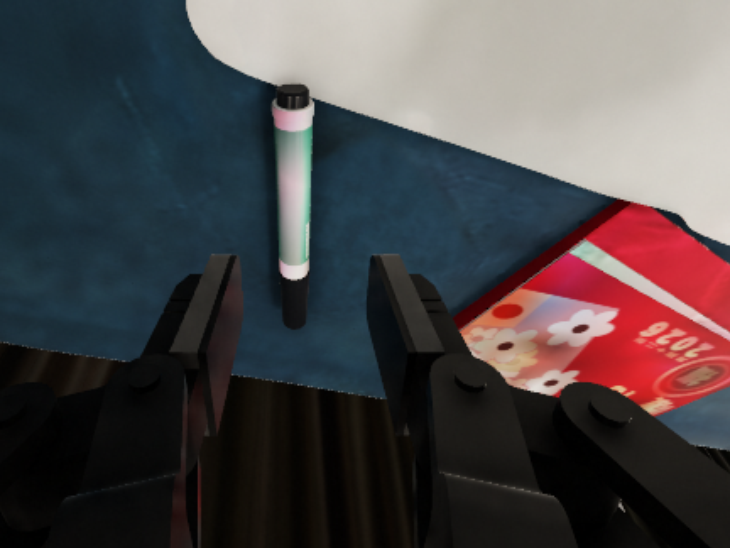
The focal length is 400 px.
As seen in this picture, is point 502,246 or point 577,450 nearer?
point 577,450

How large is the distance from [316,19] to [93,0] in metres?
0.075

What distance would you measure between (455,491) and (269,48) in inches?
5.38

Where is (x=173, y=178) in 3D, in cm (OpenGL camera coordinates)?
(-8.8, 4.4, -16.5)

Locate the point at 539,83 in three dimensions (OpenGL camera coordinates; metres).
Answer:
(0.061, 0.072, -0.152)

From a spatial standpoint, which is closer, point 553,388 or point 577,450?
point 577,450

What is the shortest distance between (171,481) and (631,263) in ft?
0.801

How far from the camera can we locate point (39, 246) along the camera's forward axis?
7.17 inches

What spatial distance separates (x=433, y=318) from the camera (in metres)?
0.092

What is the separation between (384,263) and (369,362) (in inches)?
7.97

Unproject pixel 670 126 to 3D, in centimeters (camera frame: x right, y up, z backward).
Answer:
(11.4, 6.0, -17.2)

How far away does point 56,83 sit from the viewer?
0.126 metres

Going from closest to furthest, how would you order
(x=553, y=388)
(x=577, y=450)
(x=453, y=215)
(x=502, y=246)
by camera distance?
(x=577, y=450) < (x=453, y=215) < (x=502, y=246) < (x=553, y=388)

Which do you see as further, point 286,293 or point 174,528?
point 286,293

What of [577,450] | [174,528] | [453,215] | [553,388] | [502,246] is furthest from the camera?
[553,388]

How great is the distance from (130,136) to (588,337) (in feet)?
0.901

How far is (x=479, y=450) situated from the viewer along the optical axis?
0.202ft

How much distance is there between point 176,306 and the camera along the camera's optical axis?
86mm

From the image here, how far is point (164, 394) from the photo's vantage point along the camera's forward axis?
0.061 meters

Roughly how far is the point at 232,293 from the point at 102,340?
0.636 feet

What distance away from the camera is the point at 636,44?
14.5 cm

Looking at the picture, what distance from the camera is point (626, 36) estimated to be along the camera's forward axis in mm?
143

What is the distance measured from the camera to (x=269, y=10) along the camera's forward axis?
12.0cm
